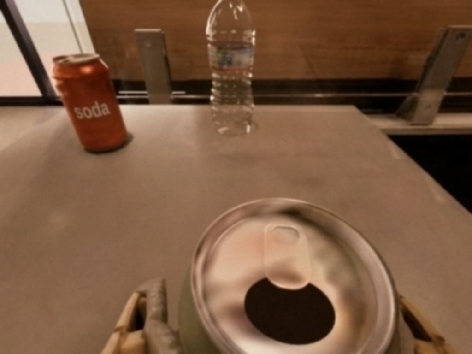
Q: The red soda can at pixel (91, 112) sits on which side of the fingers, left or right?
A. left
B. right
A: A.
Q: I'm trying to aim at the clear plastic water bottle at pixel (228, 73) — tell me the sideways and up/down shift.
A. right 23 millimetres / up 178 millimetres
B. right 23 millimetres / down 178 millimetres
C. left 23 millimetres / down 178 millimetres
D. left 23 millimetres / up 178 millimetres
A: D.
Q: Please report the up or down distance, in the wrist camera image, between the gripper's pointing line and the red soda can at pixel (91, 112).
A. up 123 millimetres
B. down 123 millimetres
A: A.
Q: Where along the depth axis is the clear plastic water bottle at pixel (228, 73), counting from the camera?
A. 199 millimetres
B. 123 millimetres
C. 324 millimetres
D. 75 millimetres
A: C.
